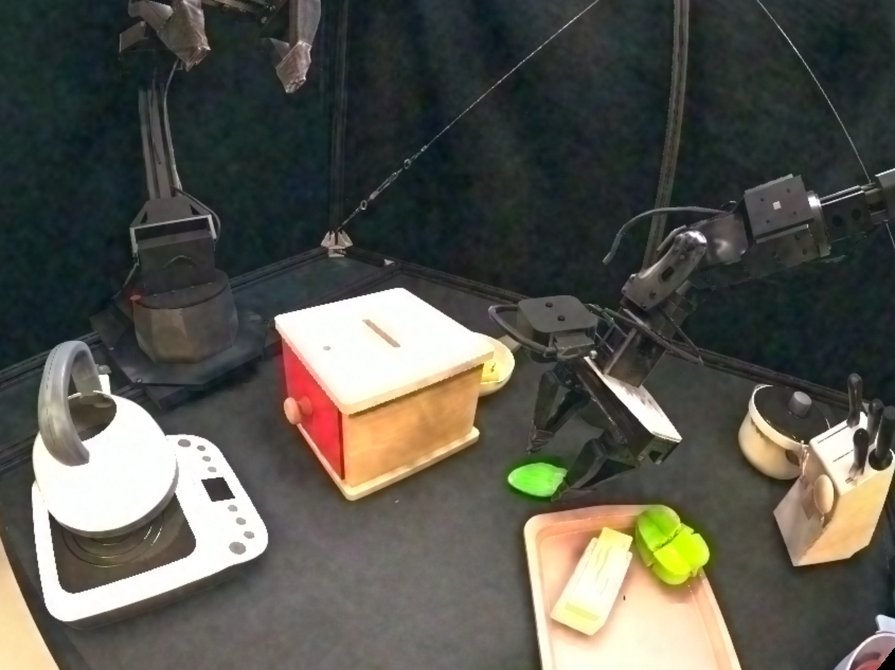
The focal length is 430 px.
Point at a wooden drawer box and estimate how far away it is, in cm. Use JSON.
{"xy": [397, 385], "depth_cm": 30.9}
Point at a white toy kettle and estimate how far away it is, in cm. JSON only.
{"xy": [115, 491], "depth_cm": 22.3}
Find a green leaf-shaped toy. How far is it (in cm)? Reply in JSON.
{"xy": [537, 486], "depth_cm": 34.3}
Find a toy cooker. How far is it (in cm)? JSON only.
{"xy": [178, 551], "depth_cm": 22.7}
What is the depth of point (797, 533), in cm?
21.1
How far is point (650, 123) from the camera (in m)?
0.503
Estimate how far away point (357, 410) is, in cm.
29.2
